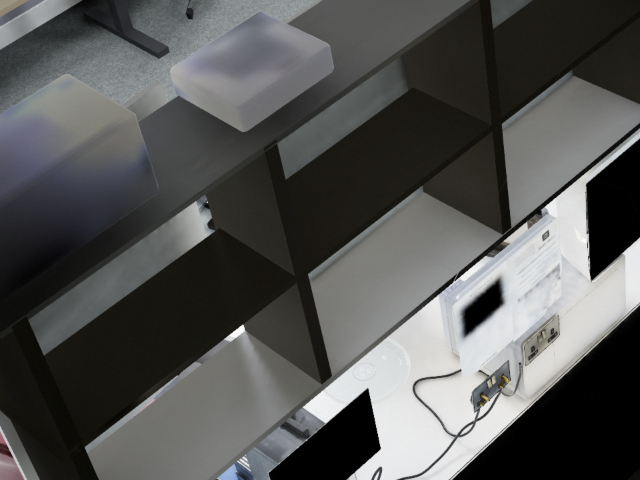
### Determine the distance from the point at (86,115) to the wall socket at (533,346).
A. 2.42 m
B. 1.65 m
B.

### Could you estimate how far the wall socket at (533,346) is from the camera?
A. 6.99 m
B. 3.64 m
B.

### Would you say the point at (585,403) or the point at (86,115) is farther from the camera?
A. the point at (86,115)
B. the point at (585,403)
B.

